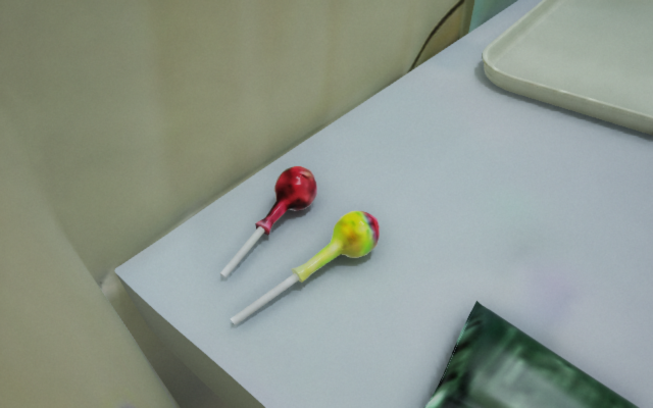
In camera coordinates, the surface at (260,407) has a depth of twenty centimetres.
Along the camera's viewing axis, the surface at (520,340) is nineteen centimetres out.
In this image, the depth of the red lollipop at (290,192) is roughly twenty-seven centimetres.
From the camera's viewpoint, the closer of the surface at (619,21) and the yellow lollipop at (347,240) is the yellow lollipop at (347,240).
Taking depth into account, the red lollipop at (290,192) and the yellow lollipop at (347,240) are five centimetres apart.
